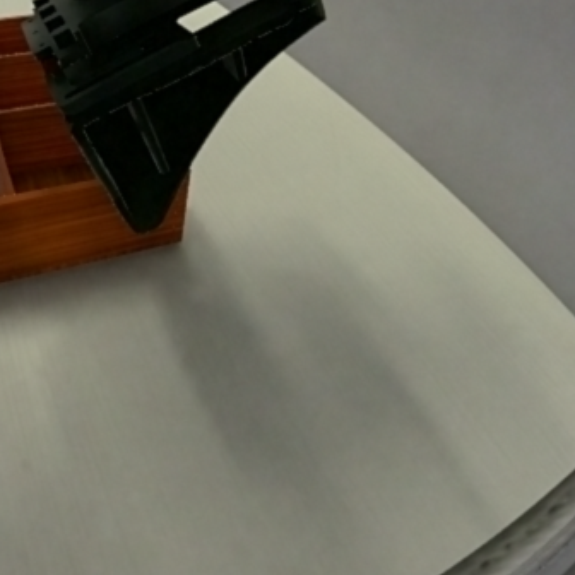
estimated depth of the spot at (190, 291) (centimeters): 27
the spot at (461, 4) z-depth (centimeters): 35
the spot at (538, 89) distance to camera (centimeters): 32
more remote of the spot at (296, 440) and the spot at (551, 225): spot at (551, 225)
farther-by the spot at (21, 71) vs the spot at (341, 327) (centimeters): 5
